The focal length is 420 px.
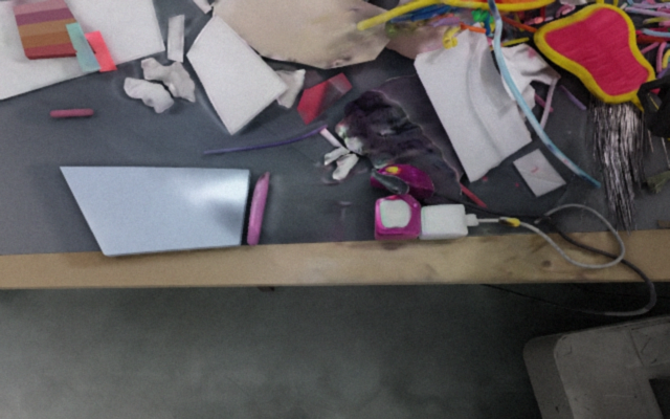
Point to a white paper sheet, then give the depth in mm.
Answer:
(467, 85), 553 mm

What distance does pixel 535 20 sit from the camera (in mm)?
660

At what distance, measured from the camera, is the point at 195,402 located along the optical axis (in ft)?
3.899

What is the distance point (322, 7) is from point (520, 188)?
417 millimetres

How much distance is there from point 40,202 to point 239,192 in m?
0.290

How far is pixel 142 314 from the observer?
50.39 inches

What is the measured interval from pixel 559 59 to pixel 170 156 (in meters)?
0.588

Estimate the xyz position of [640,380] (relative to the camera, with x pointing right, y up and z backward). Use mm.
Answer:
(685, -384, -938)

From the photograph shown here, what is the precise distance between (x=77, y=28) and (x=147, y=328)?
888 mm

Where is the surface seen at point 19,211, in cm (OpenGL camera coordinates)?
(-45.0, -0.2, -59.6)

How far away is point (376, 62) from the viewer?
0.656 meters

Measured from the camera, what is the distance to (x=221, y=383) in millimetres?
1202

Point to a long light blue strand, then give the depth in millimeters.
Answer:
[529, 116], 525 millimeters

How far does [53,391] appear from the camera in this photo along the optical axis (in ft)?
3.989

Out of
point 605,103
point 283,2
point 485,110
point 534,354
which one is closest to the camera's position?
point 485,110

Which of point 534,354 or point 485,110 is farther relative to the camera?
point 534,354

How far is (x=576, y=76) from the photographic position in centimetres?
63.1

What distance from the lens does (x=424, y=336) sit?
1.222m

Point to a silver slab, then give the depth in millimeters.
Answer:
[107, 206], 579 millimeters

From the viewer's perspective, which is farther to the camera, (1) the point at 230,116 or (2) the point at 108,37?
(2) the point at 108,37
